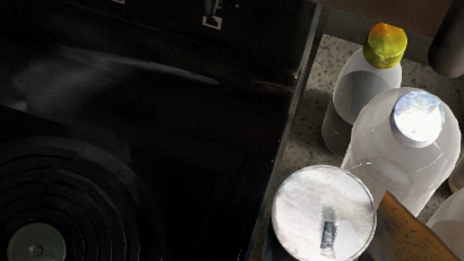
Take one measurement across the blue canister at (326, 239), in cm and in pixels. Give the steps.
True size ≈ 8.1 cm
Edges: (271, 203), (357, 260)
Apparent size = √((357 - 271)² + (260 - 203)²) = 103 px
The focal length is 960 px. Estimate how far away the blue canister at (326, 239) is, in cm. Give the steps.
Depth = focal length × true size / apparent size = 960 × 8.1 / 103 = 75.5 cm
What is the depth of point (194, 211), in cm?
85.0
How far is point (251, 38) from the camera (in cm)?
72.3
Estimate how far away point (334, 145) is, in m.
0.901
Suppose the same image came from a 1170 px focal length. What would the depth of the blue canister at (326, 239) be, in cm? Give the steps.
Depth = focal length × true size / apparent size = 1170 × 8.1 / 103 = 92.0 cm
